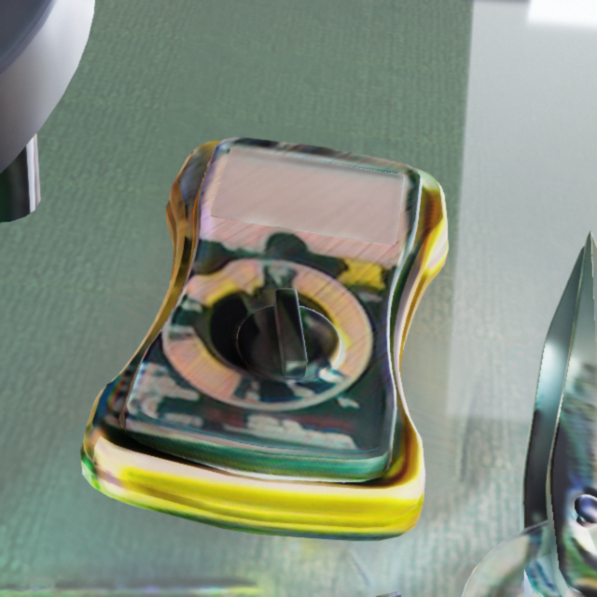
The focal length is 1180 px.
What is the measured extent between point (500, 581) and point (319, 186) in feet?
0.392

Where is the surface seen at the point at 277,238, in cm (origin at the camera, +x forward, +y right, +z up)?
(29.8, -0.5, 1.5)

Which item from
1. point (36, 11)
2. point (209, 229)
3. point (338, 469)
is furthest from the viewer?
point (209, 229)

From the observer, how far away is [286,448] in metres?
0.247

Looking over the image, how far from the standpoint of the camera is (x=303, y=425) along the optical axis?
253mm

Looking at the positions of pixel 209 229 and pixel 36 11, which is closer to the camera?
pixel 36 11

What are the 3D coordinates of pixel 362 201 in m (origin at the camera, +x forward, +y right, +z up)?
(0.312, 0.017, 0.026)

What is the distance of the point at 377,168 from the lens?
0.324 meters

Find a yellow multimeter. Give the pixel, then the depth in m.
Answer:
(296, 429), 0.252 m

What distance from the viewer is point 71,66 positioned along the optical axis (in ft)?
0.466

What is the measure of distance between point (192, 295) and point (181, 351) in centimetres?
1.9

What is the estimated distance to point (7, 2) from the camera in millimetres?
134

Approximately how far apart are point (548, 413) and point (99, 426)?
0.352 feet

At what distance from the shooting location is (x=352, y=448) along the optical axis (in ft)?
0.818

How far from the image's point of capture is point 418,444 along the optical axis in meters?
0.258

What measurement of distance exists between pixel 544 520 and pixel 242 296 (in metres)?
0.087

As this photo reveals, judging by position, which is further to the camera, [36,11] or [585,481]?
[585,481]

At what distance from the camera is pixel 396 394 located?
267 millimetres
